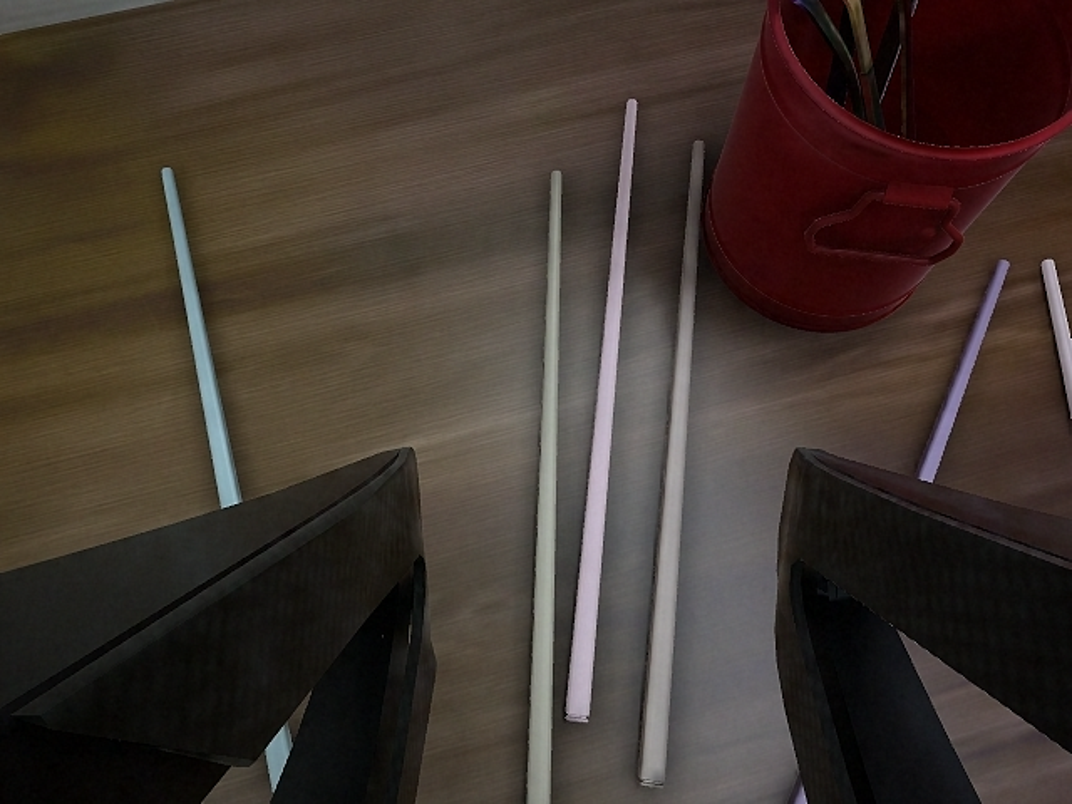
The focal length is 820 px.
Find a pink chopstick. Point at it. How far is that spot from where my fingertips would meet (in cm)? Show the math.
Where the fingertips would meet: at (596, 508), depth ≈ 8.4 cm
Pink chopstick: at (592, 548), depth ≈ 27.3 cm
Ahead = object depth − fingertip depth = 27.3 − 8.4 = 18.9 cm
Right of the fingertips ≈ 1.3 cm
Down from the fingertips ≈ 3.8 cm
Total distance = √(ahead² + right² + down²) = √(18.9² + 1.3² + 3.8²) = 19.3 cm
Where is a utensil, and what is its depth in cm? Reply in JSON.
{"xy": [863, 51], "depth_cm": 23.6}
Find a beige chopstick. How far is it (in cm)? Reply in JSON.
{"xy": [677, 434], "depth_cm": 28.7}
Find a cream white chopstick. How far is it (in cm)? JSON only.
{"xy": [1066, 360], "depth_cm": 30.0}
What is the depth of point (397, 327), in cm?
30.4
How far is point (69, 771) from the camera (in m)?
0.026
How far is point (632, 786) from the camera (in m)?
0.258
